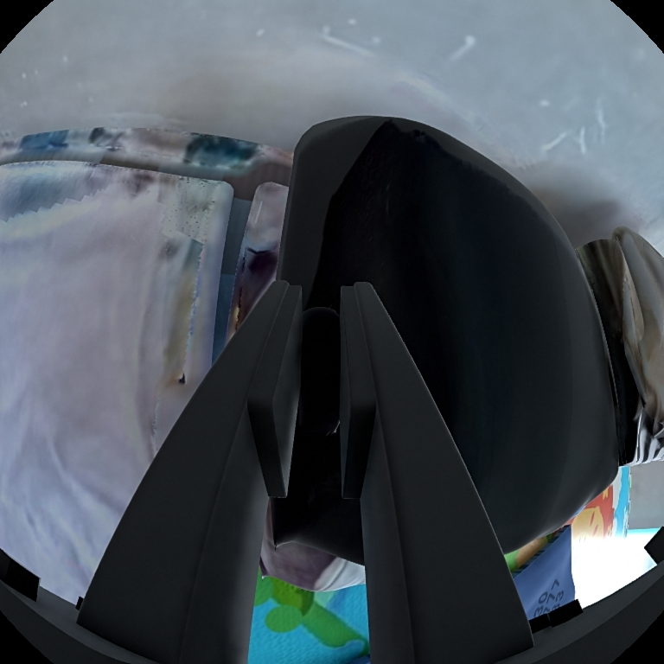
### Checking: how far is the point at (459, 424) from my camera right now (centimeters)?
8.0

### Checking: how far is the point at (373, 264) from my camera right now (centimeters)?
9.8

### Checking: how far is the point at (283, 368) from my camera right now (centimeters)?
4.2

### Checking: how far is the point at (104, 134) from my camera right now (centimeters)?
16.0

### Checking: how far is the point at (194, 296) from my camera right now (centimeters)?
14.8

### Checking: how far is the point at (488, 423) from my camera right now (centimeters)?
8.4

